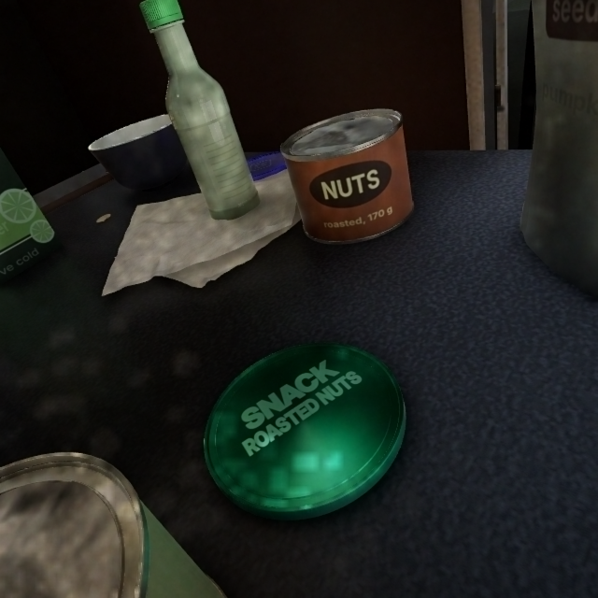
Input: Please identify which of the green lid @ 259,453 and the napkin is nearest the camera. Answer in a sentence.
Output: From the camera's viewpoint, the closer of the green lid @ 259,453 and the napkin is the green lid.
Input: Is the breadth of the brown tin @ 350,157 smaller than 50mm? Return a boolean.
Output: false
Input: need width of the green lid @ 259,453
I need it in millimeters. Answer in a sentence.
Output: Measured across, the green lid @ 259,453 comes to 84mm.
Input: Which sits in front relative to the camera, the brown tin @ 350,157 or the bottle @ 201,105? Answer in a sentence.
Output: From the camera's viewpoint, the closer of the brown tin @ 350,157 and the bottle @ 201,105 is the brown tin.
